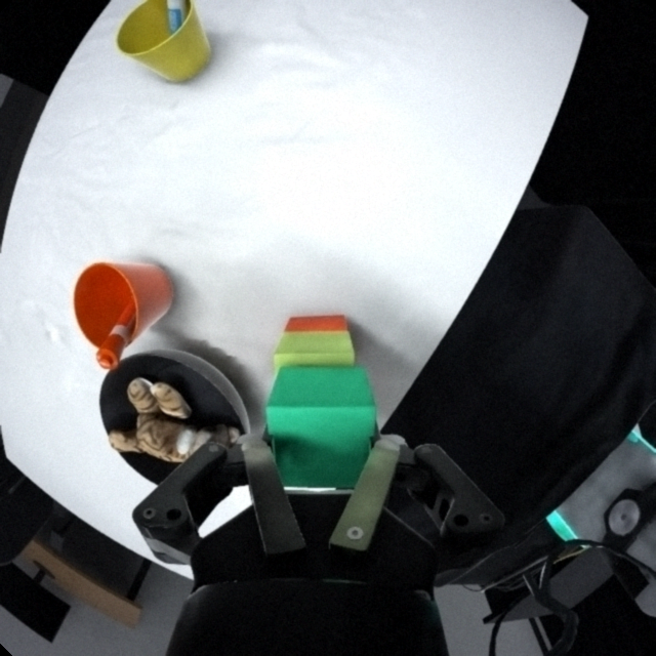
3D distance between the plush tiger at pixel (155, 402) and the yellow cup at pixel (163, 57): 345mm
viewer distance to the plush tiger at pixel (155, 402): 304mm
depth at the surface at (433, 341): 311mm
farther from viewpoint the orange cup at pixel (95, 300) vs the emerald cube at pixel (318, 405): the orange cup
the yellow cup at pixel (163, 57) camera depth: 173mm
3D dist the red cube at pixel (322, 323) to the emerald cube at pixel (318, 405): 130mm
